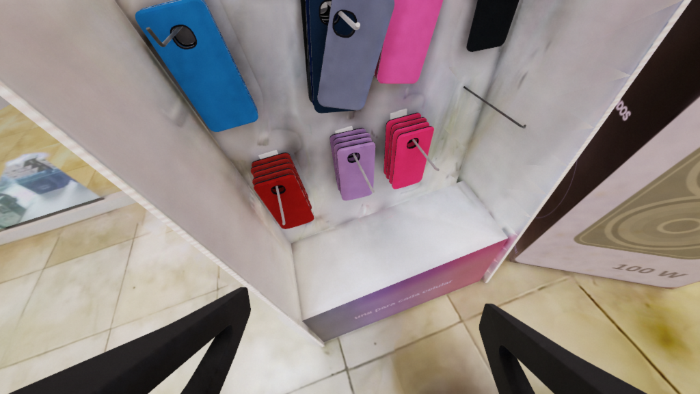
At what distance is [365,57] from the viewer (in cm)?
28.8

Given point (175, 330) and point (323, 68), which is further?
point (323, 68)

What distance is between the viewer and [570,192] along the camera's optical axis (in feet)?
1.88

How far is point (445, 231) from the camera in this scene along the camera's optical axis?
0.65m

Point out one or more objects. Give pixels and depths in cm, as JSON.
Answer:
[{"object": "hanging greyish blue case", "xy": [357, 63], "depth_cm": 29.2}, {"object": "hanging blue cases", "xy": [228, 96], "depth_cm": 34.3}, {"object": "hanging black case", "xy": [495, 13], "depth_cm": 38.9}]

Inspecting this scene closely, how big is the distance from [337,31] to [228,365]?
33.9cm

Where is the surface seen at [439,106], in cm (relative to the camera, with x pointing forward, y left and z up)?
(52.3, -19.2, 19.4)

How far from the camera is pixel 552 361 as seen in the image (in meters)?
0.07

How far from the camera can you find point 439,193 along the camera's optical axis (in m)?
0.72

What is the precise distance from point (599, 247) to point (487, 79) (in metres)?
0.56

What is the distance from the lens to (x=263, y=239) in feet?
1.67

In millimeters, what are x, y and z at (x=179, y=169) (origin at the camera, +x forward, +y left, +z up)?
(290, 202, 33)

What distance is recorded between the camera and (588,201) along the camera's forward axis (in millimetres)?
538

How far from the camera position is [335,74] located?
0.974 ft

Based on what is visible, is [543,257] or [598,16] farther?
[543,257]

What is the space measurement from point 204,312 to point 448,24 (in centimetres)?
49.8

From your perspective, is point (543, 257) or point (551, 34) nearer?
point (551, 34)

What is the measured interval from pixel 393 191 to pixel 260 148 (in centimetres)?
38.8
